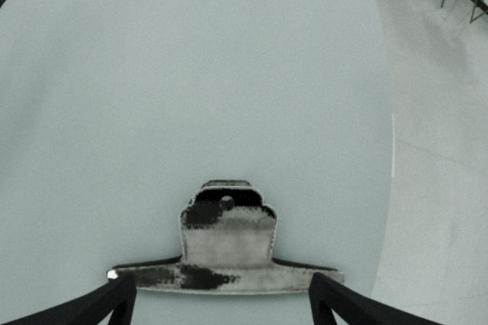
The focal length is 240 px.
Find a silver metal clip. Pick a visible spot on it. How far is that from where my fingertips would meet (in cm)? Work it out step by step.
Where the fingertips would meet: pixel (222, 286), depth ≈ 11.1 cm
Silver metal clip: pixel (236, 260), depth ≈ 15.1 cm
Ahead = object depth - fingertip depth = 15.1 - 11.1 = 4.0 cm
Right of the fingertips ≈ 1.0 cm
Down from the fingertips ≈ 0.1 cm
Distance = sqrt(ahead^2 + right^2 + down^2) = sqrt(4.0^2 + 1.0^2 + 0.1^2) = 4.1 cm
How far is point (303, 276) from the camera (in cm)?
15.4
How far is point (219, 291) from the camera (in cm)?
15.6
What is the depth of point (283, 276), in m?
0.154
